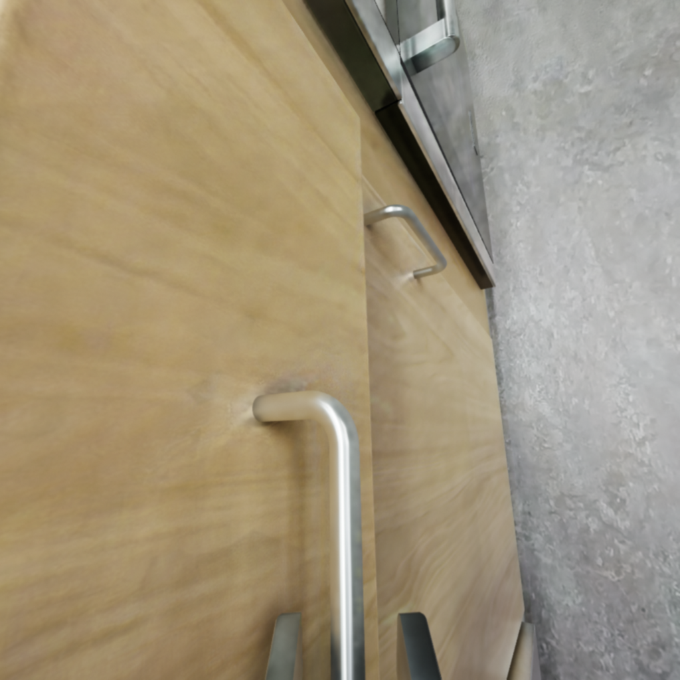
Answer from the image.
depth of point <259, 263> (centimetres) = 12.0
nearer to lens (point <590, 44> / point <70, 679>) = point <70, 679>
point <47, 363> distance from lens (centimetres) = 6.6
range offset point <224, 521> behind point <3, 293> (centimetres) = 3.2
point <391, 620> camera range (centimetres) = 20.9
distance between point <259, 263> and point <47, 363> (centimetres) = 6.7
